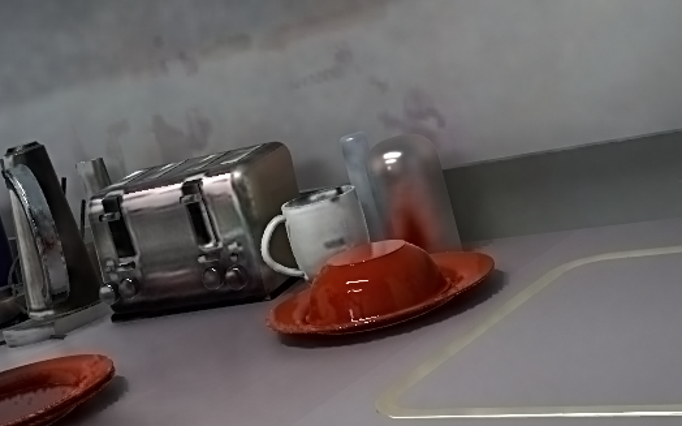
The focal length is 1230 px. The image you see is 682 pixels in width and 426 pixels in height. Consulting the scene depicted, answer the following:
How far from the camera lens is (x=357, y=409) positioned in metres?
1.046

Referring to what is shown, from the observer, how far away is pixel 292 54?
1.688 meters

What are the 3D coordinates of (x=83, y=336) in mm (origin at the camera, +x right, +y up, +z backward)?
(-346, -166, -1650)

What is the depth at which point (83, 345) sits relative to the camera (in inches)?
62.74

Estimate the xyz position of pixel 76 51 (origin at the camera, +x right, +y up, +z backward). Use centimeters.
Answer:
(-41.5, 25.2, -193.2)

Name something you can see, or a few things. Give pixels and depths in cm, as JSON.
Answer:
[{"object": "steel kettle", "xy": [44, 233], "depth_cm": 163.8}, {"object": "white mug", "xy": [333, 218], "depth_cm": 149.5}, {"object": "toaster", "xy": [189, 250], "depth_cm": 159.0}]

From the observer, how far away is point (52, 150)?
2031 mm

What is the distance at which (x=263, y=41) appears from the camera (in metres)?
1.710

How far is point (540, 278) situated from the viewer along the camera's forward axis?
4.274 ft

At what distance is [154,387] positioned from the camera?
1.295 metres

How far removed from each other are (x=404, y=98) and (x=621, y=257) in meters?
0.416

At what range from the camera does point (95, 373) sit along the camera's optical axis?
1.317 metres
